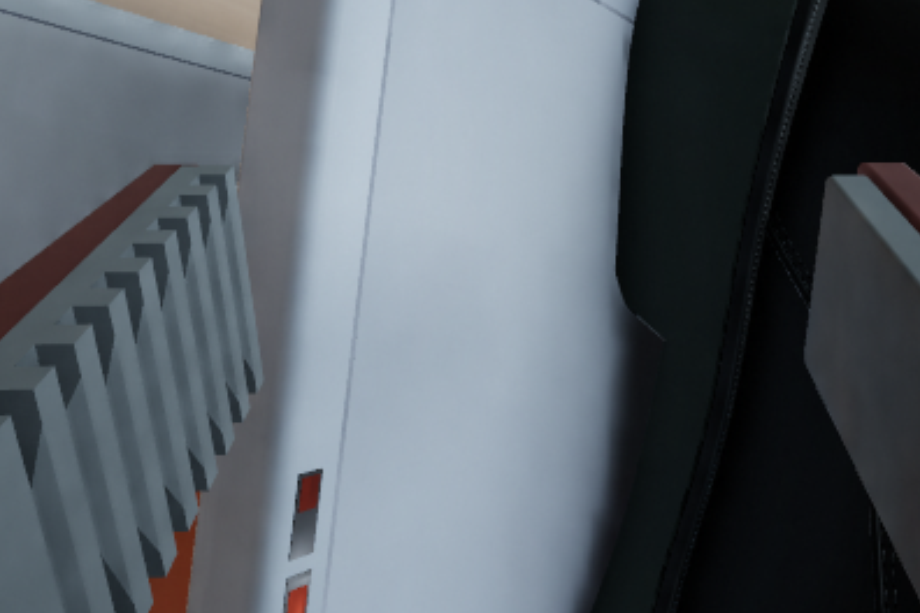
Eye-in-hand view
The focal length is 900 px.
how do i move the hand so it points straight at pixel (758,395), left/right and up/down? 3.8 centimeters to the right and 5.9 centimeters down.
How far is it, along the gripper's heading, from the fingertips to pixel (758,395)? 6.5 centimeters.
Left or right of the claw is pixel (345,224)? Left.
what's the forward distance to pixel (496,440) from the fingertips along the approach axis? 4.7 centimeters.
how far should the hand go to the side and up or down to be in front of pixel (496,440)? 0.7 centimeters to the left and 5.4 centimeters down.
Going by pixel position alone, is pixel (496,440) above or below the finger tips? Below.
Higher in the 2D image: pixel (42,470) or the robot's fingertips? The robot's fingertips.
